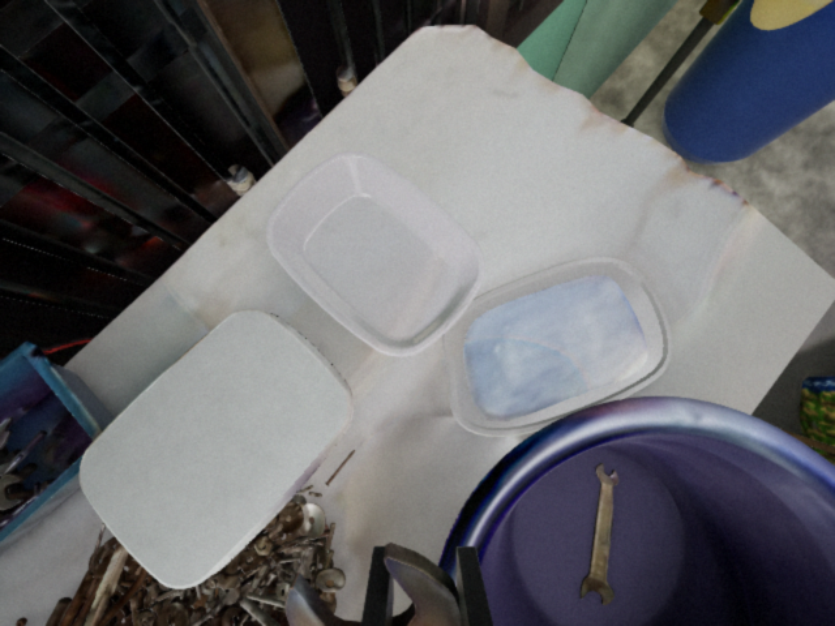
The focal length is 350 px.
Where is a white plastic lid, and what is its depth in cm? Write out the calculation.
Position in the image: (261, 417)
Endpoints: (154, 381), (281, 509)
Span in pixels = √((281 − 154)² + (509 − 381)²) = 180 px
True span ≈ 15.0 cm
Distance from the camera = focal length × true span ÷ span in pixels = 350 × 15.0 ÷ 180 = 29.2 cm
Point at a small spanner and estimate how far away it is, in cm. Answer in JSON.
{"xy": [603, 528], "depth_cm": 34.1}
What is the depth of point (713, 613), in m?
0.30
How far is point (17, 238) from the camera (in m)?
0.29
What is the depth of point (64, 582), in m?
0.33
